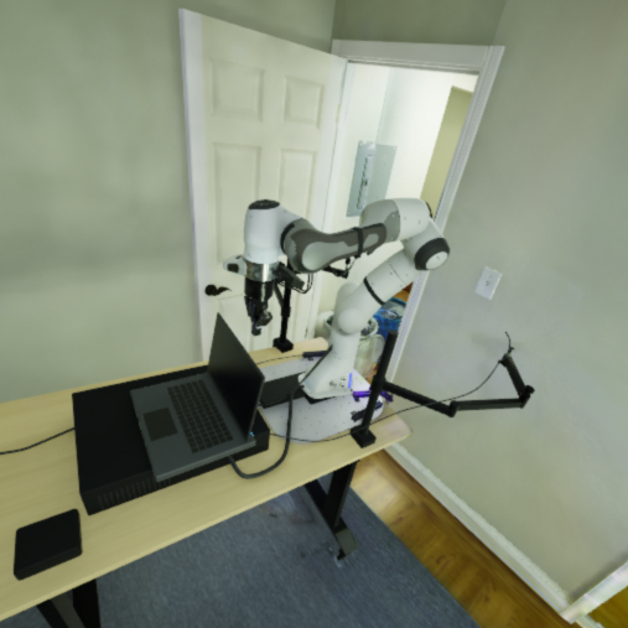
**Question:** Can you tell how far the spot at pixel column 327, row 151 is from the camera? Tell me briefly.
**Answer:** Around 2.07 m.

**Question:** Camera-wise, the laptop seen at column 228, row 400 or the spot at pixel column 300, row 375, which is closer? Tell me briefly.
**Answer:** It looks like the laptop seen at column 228, row 400 is nearer.

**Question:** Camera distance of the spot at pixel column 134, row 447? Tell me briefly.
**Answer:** 0.94 m or so.

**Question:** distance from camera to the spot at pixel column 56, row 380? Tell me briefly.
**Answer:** 1.85 m from the camera.

